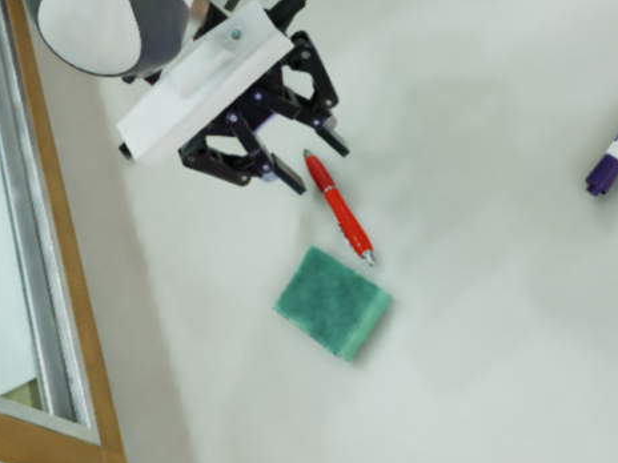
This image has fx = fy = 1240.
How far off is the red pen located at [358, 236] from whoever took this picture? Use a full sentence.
The scene depth at the red pen located at [358, 236] is 38.1 inches.

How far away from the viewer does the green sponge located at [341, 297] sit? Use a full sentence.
Relative to the camera, the green sponge located at [341, 297] sits at a depth of 37.3 inches.

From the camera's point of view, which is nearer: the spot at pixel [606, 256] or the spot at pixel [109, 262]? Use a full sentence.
Comparing the spot at pixel [606, 256] with the spot at pixel [109, 262], the nearer to the camera is the spot at pixel [606, 256].

